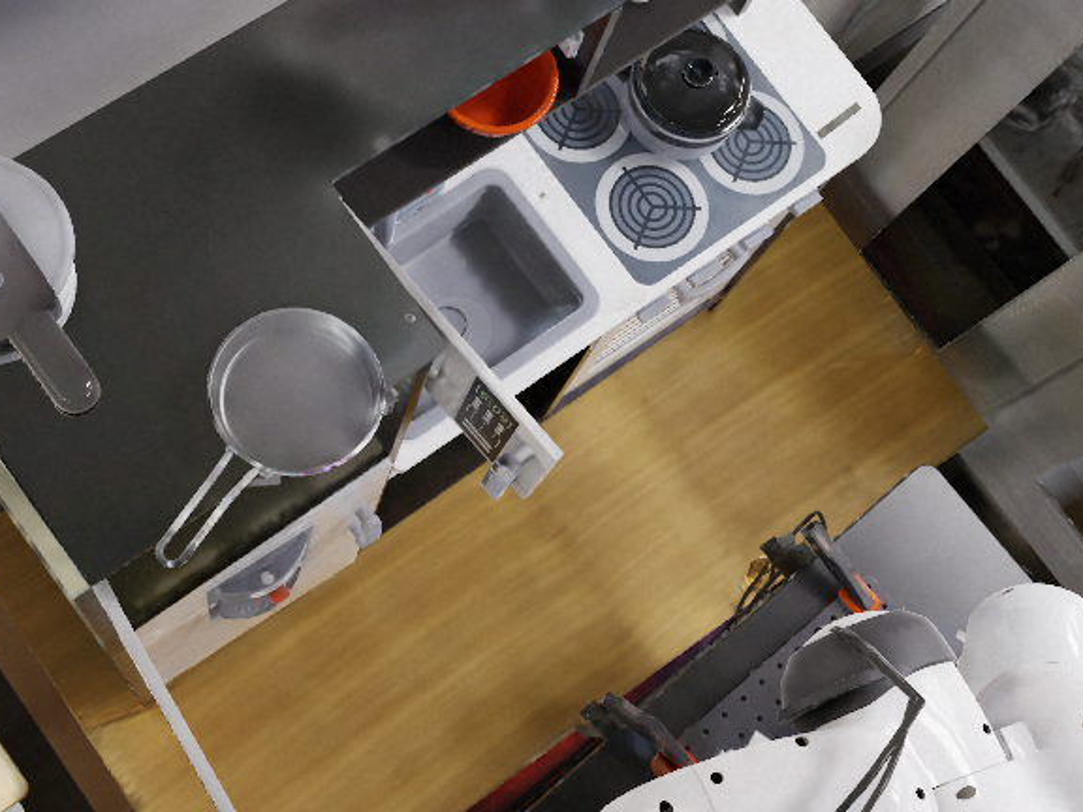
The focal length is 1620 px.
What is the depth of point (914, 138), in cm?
218.4
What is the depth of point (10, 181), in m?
1.056
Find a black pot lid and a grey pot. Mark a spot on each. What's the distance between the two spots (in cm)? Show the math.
Black pot lid: pixel (696, 89), depth ≈ 160.1 cm
Grey pot: pixel (640, 124), depth ≈ 162.3 cm
Gap across the image ≈ 6.3 cm
Depth gap = 162.3 − 160.1 = 2.2 cm
Total distance = √(gap across the image² + depth gap²) = √(6.3² + 2.2²) = 6.7 cm
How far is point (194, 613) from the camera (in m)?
1.522
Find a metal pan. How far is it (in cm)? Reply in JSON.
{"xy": [266, 401], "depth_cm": 113.9}
